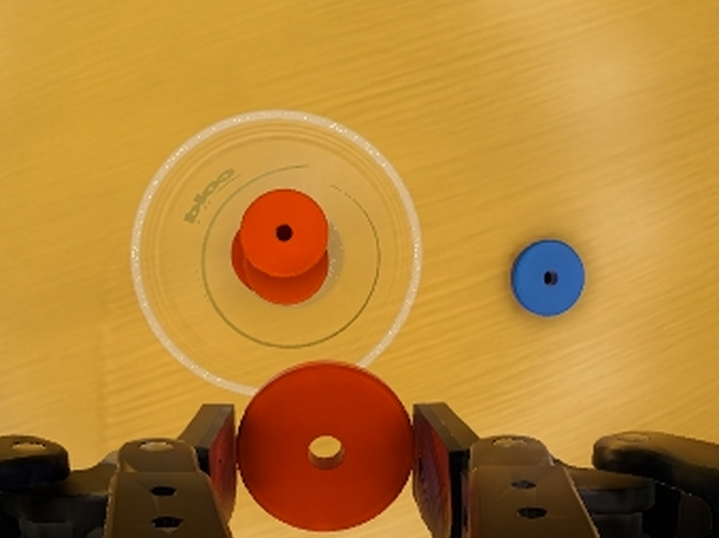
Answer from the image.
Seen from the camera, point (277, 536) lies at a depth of 32.3 centimetres.
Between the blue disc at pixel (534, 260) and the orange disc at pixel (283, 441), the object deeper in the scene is the blue disc.
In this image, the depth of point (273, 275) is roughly 28.1 centimetres.
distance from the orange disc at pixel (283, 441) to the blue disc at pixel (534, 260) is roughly 21.3 centimetres
